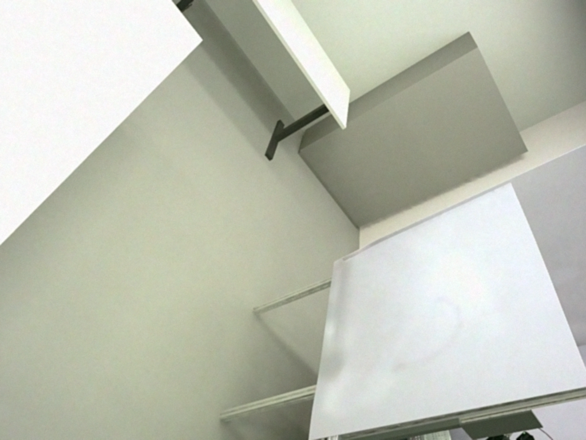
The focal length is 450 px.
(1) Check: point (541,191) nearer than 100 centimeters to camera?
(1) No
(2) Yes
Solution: 1
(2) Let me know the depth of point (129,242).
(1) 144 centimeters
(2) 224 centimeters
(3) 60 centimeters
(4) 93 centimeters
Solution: 2
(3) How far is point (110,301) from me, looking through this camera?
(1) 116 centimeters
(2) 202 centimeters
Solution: 2
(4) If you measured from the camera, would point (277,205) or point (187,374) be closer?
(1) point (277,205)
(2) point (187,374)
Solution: 2
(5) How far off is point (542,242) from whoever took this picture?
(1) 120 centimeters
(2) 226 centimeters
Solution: 2
